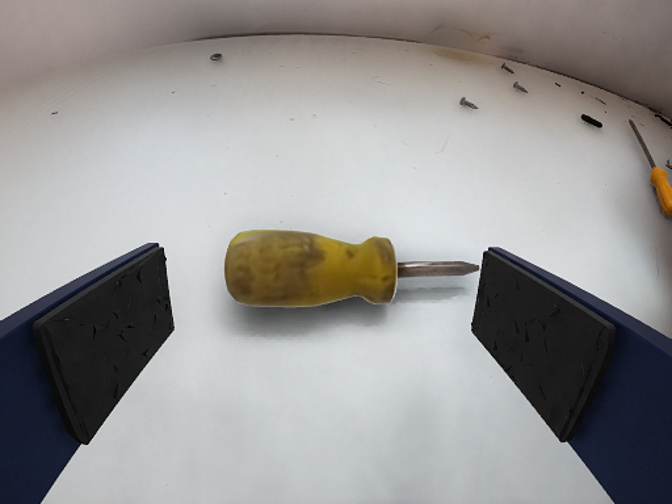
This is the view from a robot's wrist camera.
### Pick the nearer of the spot at (311, 267) and the yellow handled screwdriver near (667, 206).
A: the yellow handled screwdriver near (667, 206)
B: the spot at (311, 267)
B

### What depth would a depth sensor at the camera report for the stubby dirty yellow screwdriver near (272, 269)?
A: 23 centimetres
B: 12 centimetres
B

### Between the spot at (309, 269) and the spot at (61, 290), which is nearer the lens?
A: the spot at (61, 290)
B: the spot at (309, 269)
A

